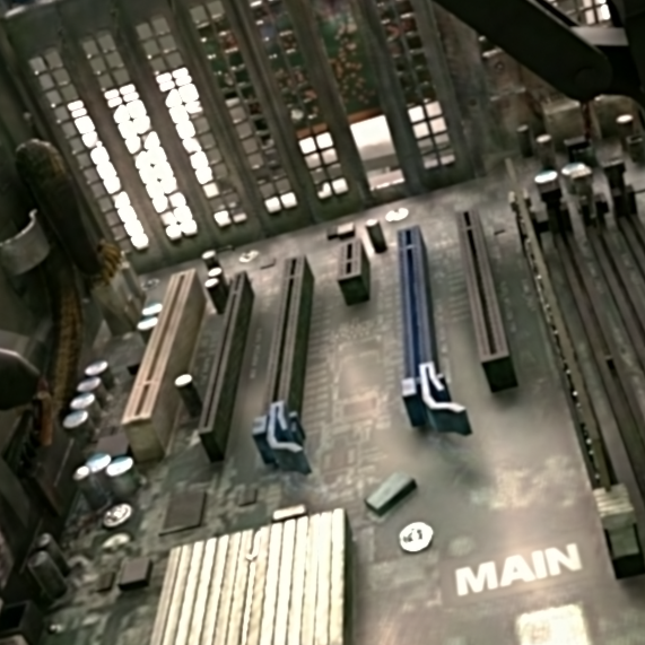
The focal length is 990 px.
Along the viewing direction, how far away is the memory stick near column 603, row 468? (Unit: inches) A rough figure will do.
Answer:
About 7 inches
Along the viewing direction, how far away is the spot at column 486, row 523? (Unit: inches) A rough figure will do.
Answer:
About 9 inches
Along the viewing direction, how far away is the spot at column 121, row 611? (Unit: inches) A rough figure will do.
Answer:
About 9 inches
Along the viewing direction, how far away is the spot at column 66, row 531? (Unit: inches) A rough figure will do.
Answer:
About 11 inches
Along the viewing direction, how far away is the spot at column 44, row 406? (Unit: inches) A rough figure will do.
Answer:
About 10 inches
Along the viewing direction, how far away is the spot at column 400, row 226? (Unit: inches) A rough figure will do.
Answer:
About 14 inches
Give me the range from the camera to the spot at column 43, row 338. (Unit: inches) A rough figure will do.
Answer:
About 13 inches
